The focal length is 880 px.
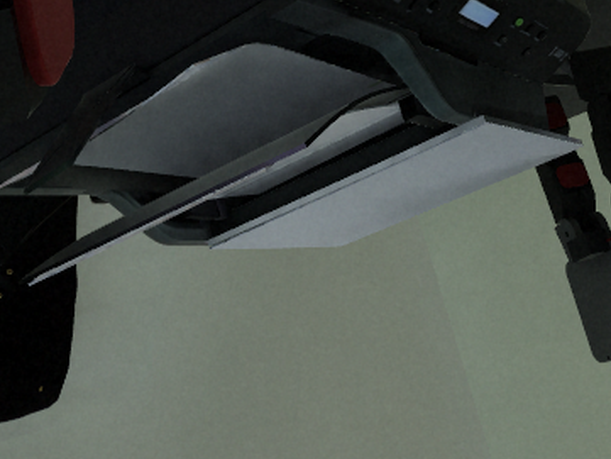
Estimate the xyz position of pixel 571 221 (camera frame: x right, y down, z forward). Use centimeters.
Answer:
(28.7, -0.9, 94.5)

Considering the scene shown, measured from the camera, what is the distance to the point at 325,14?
20.43 inches

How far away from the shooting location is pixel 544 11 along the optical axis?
2.276 ft

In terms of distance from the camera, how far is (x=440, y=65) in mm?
630

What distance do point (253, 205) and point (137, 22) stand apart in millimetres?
279

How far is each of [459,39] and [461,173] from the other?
0.588 ft

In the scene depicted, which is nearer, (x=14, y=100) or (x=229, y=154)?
(x=14, y=100)

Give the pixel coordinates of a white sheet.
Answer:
[334, 144]

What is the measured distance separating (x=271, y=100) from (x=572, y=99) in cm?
135.4

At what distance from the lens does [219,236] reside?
81.9 centimetres

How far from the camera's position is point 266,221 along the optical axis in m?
0.788

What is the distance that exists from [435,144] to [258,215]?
0.195 m

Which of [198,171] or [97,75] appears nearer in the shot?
[97,75]

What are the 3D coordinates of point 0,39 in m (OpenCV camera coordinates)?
(-0.045, -0.028, 0.130)

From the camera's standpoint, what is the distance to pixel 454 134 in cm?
67.7

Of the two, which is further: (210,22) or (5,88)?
(210,22)

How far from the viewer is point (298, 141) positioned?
1.660ft

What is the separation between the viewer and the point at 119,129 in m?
0.615
